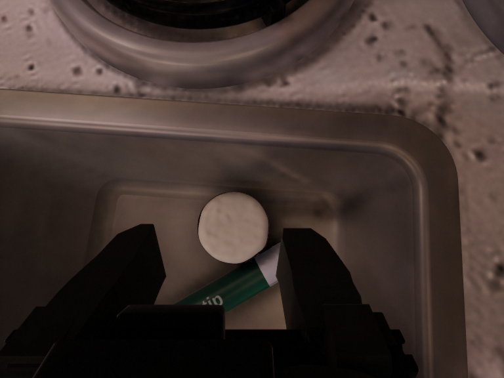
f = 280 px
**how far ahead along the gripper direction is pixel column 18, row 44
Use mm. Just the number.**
42

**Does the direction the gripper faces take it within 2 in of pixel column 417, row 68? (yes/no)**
no

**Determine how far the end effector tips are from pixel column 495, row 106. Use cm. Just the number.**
11.5

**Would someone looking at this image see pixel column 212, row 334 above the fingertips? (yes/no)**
no

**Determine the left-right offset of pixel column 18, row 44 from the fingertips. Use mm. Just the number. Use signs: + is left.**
+80

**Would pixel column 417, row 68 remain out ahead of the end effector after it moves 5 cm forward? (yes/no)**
no

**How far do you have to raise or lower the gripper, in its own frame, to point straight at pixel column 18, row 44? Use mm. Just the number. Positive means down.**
-67

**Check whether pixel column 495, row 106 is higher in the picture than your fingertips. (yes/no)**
yes

